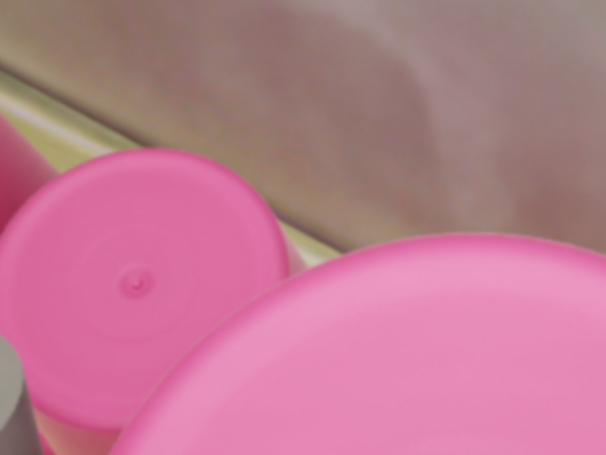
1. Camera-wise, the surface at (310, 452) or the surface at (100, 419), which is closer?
The surface at (310, 452).
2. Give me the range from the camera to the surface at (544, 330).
0.08 metres.
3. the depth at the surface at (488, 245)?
0.08 metres.
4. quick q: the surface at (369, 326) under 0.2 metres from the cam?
Yes.
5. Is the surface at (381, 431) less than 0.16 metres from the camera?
Yes.
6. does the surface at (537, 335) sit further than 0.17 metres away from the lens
No.
